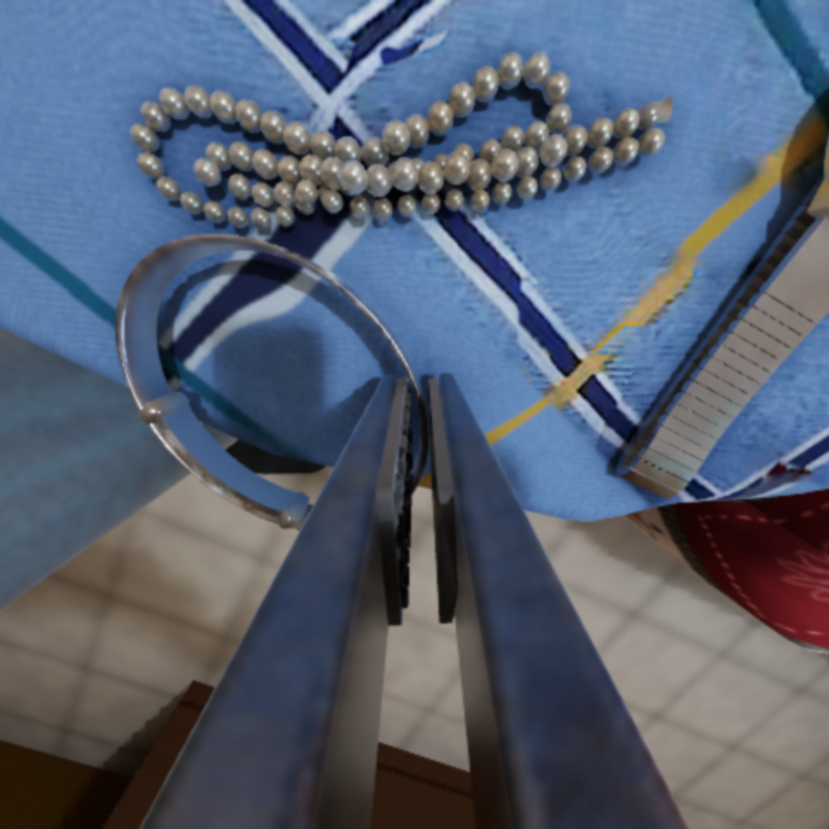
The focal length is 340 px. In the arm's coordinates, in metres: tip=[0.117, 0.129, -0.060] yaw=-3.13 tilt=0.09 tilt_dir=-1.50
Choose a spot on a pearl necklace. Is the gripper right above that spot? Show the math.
Pearl necklace: pixel (334, 161)
Going straight down, the gripper lands at: (420, 407)
Offset right in the picture ≈ -0.016 m
Offset up in the picture ≈ 0.059 m
Picture right, in the arm's axes = (cos(yaw), sin(yaw)) = (cos(-3.13), sin(-3.13)) = (-1.000, -0.012)
Picture up, in the arm's axes = (-sin(yaw), cos(yaw)) = (0.012, -1.000)
Move = offset right × picture right + offset up × picture up = -0.016 × (-1.000, -0.012) + 0.059 × (0.012, -1.000) = (0.017, -0.059) m
Target = tip + move = (0.117, 0.129) + (0.017, -0.059) = (0.134, 0.070) m
Distance to move = √(0.017² + (-0.059)²) = 0.061 m
Lined up (within 0.02 m)? 0.061 ≥ 0.02, so no
